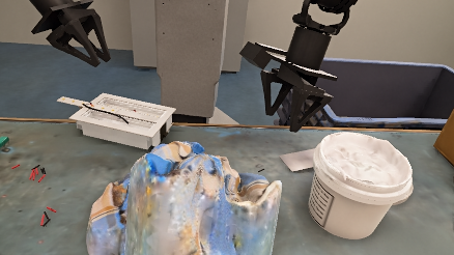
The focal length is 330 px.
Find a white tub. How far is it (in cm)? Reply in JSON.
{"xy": [368, 183], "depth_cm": 38.3}
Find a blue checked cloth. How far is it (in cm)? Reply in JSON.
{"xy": [155, 224], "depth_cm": 31.1}
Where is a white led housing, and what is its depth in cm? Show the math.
Position in the image: (151, 119)
Edges: (77, 111), (168, 130)
Size in pixels = √((168 - 77)² + (130 - 111)²) = 93 px
Actual size ≈ 16.1 cm
Distance from the camera = focal length · actual size / size in pixels = 330 · 16.1 / 93 = 57.1 cm
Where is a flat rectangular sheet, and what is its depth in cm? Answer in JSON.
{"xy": [303, 161], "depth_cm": 57.7}
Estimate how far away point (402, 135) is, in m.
0.702
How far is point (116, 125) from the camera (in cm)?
54.8
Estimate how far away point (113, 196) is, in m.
0.429
